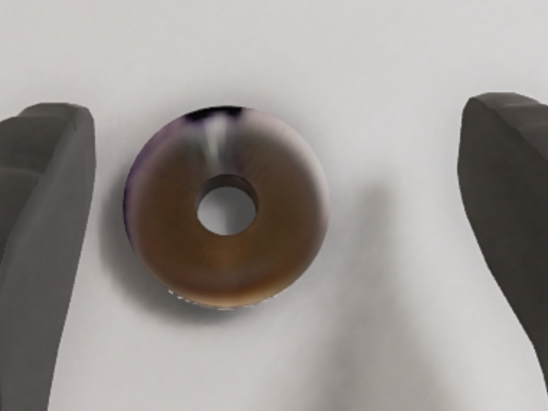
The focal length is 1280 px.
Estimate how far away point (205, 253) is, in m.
0.129
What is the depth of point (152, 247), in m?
0.129
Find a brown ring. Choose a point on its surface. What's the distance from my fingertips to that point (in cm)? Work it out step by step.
Where the fingertips would meet: pixel (281, 174), depth ≈ 11.8 cm
Brown ring: pixel (280, 255), depth ≈ 12.9 cm
Forward = object depth − fingertip depth = 12.9 − 11.8 = 1.1 cm
Right of the fingertips ≈ 0.0 cm
Down from the fingertips ≈ 0.9 cm
Total distance = √(forward² + right² + down²) = √(1.1² + 0.0² + 0.9²) = 1.4 cm
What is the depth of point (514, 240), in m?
0.108
